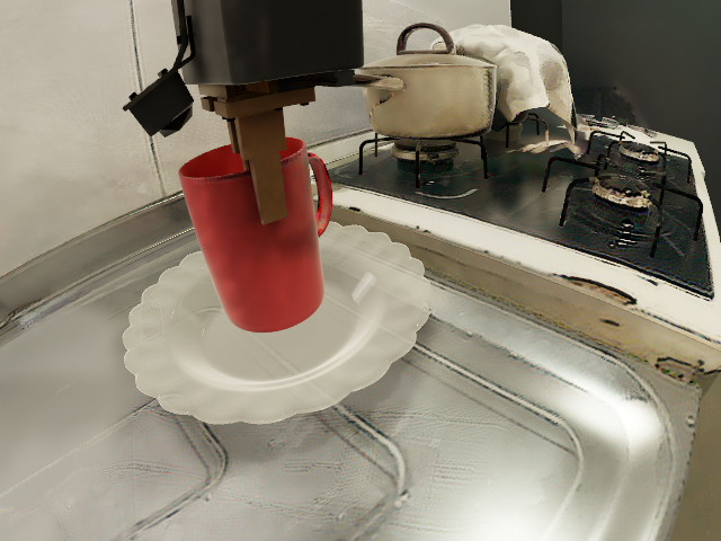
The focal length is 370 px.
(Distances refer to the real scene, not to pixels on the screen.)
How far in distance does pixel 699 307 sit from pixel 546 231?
14.4cm

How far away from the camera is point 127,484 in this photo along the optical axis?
0.505 ft

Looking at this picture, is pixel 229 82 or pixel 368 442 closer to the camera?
pixel 229 82

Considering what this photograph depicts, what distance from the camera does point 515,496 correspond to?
14.2 cm

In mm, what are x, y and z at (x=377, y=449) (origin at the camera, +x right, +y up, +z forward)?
(9, -92, 175)

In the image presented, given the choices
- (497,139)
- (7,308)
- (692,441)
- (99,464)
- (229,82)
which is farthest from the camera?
(497,139)

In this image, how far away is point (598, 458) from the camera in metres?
0.15

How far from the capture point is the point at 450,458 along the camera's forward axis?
0.545 ft

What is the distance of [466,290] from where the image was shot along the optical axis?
0.900ft

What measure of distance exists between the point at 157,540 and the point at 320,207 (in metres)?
0.24

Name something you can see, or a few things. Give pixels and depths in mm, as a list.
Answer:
- black stovetop (659, 224): 224 mm
- red cup (254, 280): 203 mm
- beige pot (430, 92): 355 mm
- white towel (525, 78): 399 mm
- saucepan lid (412, 62): 351 mm

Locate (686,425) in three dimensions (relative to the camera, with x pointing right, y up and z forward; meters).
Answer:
(0.187, -0.089, 0.140)

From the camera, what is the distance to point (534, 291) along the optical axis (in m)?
0.25

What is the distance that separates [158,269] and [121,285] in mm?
46

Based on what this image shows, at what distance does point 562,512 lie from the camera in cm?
12.9

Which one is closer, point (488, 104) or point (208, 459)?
point (208, 459)

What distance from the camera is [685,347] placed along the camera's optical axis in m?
0.17

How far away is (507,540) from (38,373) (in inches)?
14.14
